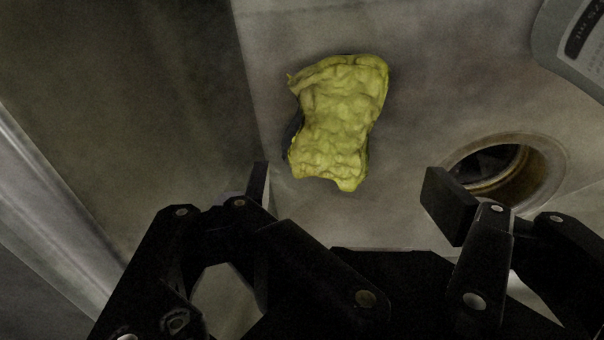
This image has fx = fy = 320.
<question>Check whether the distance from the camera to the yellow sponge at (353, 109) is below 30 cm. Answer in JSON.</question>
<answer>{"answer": true}</answer>
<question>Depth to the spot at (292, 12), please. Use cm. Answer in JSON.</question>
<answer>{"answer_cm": 18.6}</answer>
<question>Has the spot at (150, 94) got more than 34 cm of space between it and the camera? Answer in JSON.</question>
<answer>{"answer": false}</answer>
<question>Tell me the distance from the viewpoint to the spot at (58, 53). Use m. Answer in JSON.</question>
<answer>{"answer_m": 0.108}</answer>
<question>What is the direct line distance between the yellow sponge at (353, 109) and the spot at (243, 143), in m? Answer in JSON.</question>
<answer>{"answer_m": 0.091}</answer>
